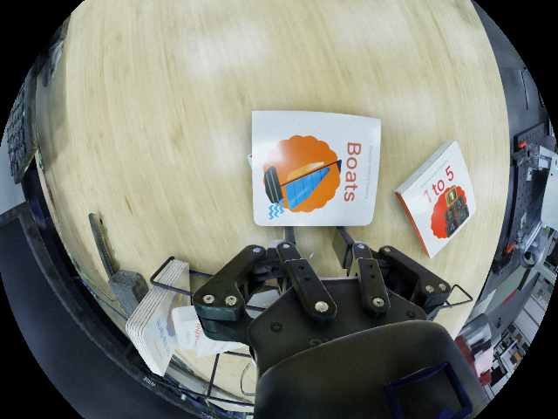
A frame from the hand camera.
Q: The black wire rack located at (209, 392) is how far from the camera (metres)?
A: 0.125
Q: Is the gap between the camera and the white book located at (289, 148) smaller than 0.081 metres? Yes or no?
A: No
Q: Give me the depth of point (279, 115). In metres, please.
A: 0.131
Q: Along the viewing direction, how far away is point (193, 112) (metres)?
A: 0.142
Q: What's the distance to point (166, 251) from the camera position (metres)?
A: 0.189
